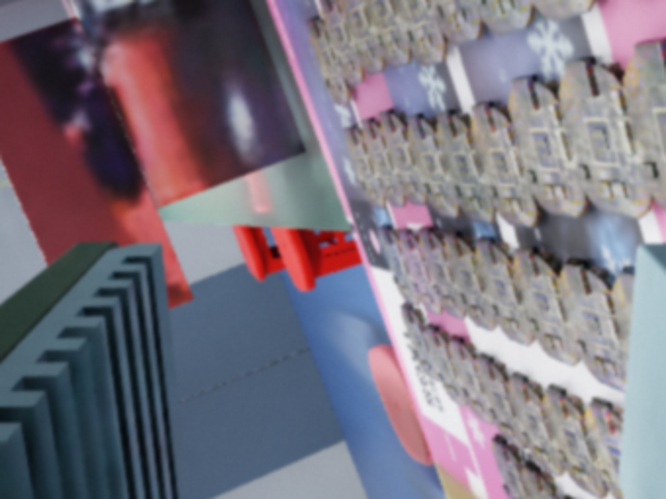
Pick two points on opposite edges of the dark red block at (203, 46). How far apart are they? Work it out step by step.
Real span ≈ 17.0 cm
Opposite edges: (106, 84), (260, 25)
Span in pixels = √((260 − 106)² + (84 − 25)²) = 165 px
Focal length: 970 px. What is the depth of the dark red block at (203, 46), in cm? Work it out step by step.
Distance = focal length × real span / span in pixels = 970 × 17.0 / 165 = 99.9 cm
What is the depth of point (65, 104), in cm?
97.0
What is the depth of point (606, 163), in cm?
35.9
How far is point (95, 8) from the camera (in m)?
0.97
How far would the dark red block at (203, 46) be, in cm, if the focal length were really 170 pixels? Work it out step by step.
Distance = focal length × real span / span in pixels = 170 × 17.0 / 165 = 17.5 cm
